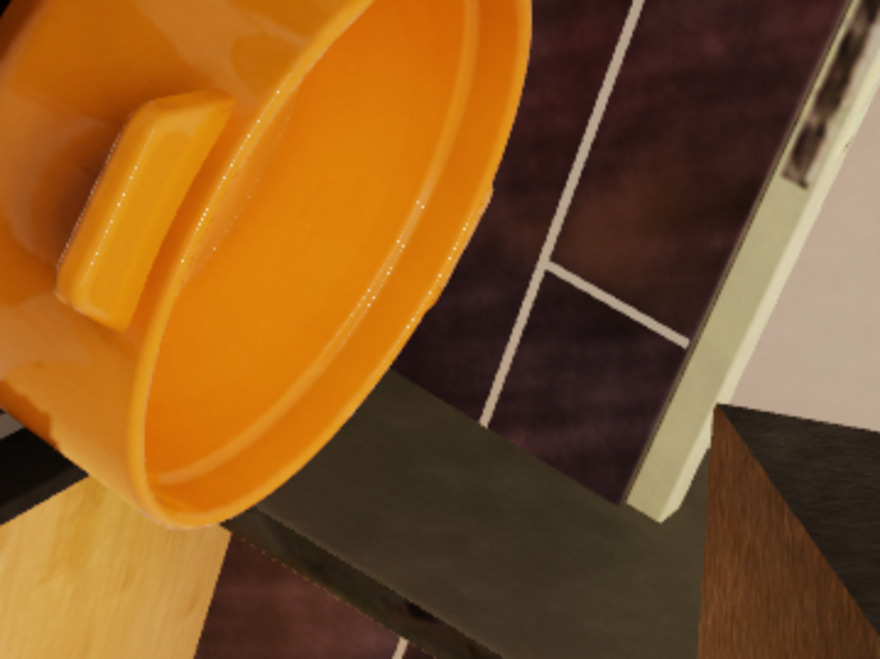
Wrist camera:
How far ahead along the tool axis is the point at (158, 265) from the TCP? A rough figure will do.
12 centimetres
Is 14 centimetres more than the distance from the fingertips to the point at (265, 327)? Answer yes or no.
No
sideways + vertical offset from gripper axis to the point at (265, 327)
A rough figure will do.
1 centimetre to the left; 4 centimetres down
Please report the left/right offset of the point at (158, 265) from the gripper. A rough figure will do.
2 centimetres to the left
